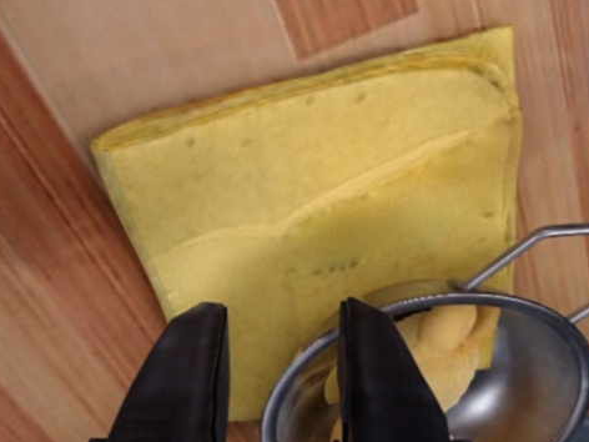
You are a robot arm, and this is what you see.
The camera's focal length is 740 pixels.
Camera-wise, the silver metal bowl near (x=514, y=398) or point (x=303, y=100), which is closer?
Point (x=303, y=100).
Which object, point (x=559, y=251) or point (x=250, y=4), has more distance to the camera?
Point (x=559, y=251).
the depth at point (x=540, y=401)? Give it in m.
Approx. 0.232 m.
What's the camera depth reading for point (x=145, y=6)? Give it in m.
Approx. 0.168 m.
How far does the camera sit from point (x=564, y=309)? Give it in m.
Approx. 0.242 m.
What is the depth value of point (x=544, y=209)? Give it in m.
Approx. 0.217 m.
